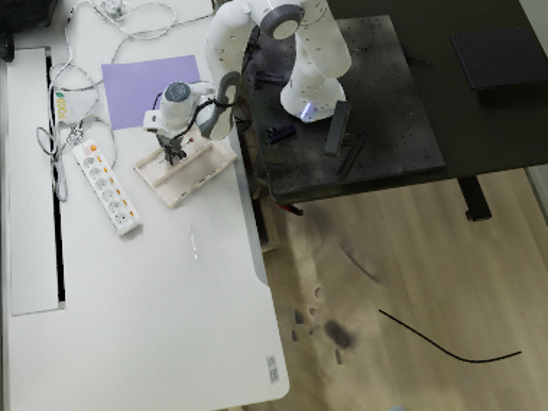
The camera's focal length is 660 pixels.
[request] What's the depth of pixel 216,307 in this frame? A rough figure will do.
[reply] Somewhere near 2.0 m.
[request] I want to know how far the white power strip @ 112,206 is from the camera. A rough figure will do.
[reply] The white power strip @ 112,206 sits about 2.0 m away.
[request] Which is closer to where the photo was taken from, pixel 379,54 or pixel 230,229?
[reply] Pixel 230,229, by the look of it.
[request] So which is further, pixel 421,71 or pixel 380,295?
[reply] Pixel 380,295 sits farther back.
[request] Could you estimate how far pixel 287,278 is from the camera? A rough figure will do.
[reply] 2.8 m from the camera.
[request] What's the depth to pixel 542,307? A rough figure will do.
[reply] Pixel 542,307 sits about 2.9 m away.
